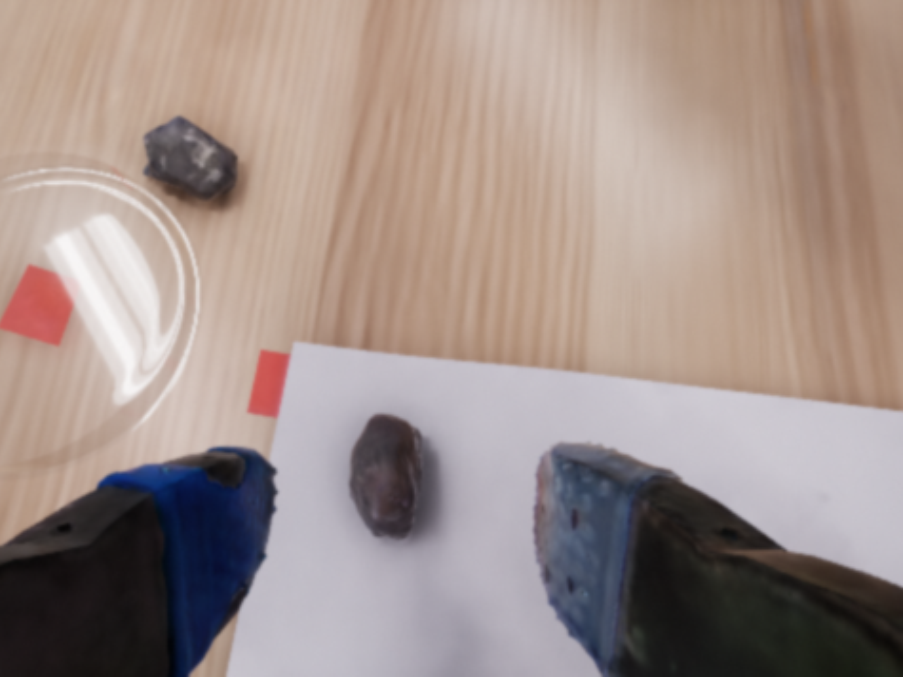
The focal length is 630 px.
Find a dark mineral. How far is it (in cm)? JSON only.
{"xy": [379, 449], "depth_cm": 15.2}
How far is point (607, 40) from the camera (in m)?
0.218
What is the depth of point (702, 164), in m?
0.202
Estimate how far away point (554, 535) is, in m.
0.095
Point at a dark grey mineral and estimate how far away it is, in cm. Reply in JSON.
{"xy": [215, 166], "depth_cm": 19.2}
